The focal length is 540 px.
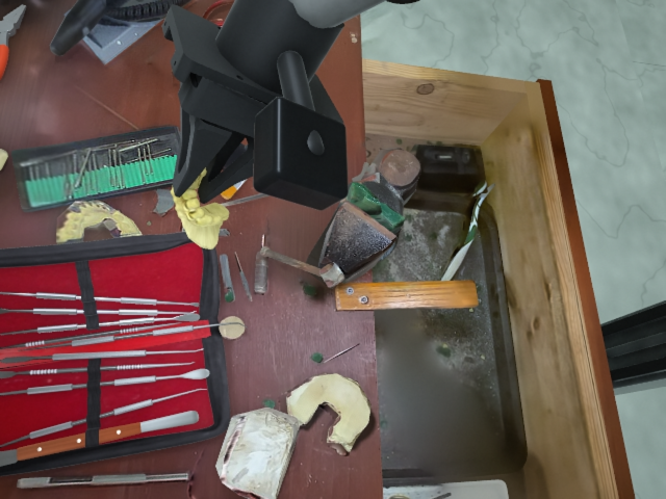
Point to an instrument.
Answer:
[191,418]

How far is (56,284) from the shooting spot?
0.439m

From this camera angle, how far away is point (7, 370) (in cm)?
44.0

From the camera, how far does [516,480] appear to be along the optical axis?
2.181 ft

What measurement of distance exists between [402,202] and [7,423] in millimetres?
372

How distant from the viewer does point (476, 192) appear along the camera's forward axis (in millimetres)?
777

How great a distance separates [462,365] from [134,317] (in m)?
0.421

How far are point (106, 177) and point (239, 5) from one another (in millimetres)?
291

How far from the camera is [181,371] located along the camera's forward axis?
1.531 feet

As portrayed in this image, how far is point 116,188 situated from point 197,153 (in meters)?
0.236

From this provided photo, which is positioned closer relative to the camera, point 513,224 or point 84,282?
point 84,282

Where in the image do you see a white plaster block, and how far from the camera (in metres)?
(258, 473), 0.418 metres

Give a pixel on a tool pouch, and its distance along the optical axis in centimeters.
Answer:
[213,404], 45.7 centimeters

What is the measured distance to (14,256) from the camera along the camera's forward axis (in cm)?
41.5

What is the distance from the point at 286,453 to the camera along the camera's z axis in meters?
0.430

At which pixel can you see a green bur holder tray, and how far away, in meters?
(145, 149), 0.533 meters

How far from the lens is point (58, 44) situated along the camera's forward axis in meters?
0.538

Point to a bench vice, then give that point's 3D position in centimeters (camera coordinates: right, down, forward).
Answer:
(343,260), at (0.9, 0.9, 45.9)

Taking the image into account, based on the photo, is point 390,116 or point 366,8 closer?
point 366,8

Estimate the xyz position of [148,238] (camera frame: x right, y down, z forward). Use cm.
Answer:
(-14.9, -0.9, 44.0)

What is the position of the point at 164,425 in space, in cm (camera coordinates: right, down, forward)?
(-13.8, 14.4, 44.6)

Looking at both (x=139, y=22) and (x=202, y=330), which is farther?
(x=139, y=22)
